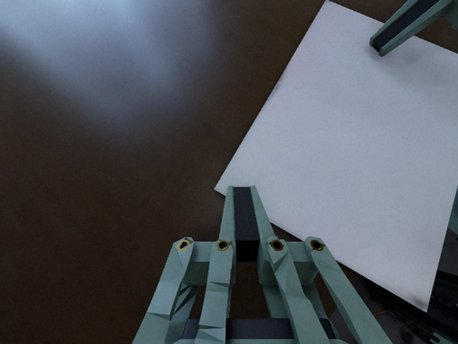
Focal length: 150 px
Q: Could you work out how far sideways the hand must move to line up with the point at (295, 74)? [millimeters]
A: 71 mm right
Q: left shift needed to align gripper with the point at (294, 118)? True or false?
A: false
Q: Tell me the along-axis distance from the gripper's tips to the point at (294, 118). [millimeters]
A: 83 mm
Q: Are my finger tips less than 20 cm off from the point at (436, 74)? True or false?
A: false
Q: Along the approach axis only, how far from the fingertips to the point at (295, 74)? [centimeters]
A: 12.5 cm
